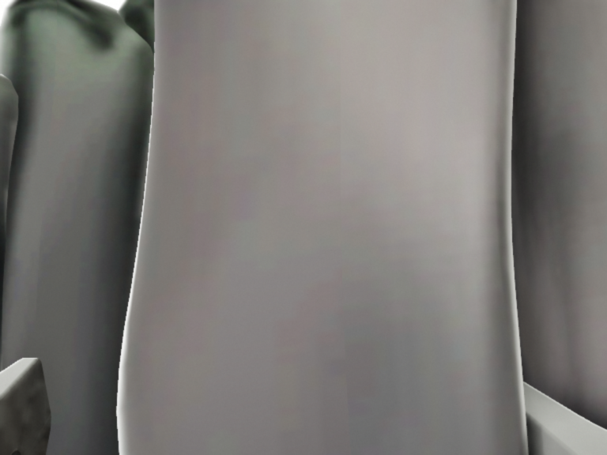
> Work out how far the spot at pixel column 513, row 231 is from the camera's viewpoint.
It's roughly 10 cm from the lens.
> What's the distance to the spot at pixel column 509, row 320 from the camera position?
Somewhere near 8 cm.
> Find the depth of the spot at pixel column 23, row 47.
Depth: 17 cm.
